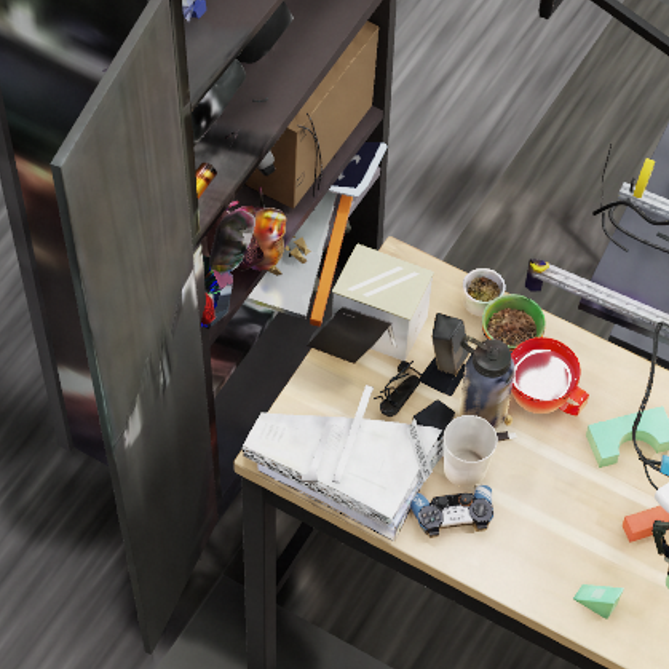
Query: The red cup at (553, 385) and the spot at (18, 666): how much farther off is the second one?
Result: approx. 0.85 m
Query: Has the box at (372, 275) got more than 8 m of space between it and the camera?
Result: no
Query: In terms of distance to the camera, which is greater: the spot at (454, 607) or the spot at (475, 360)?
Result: the spot at (454, 607)
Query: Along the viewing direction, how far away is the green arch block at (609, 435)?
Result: approx. 3.75 m
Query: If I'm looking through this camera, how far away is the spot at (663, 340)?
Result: approx. 3.99 m
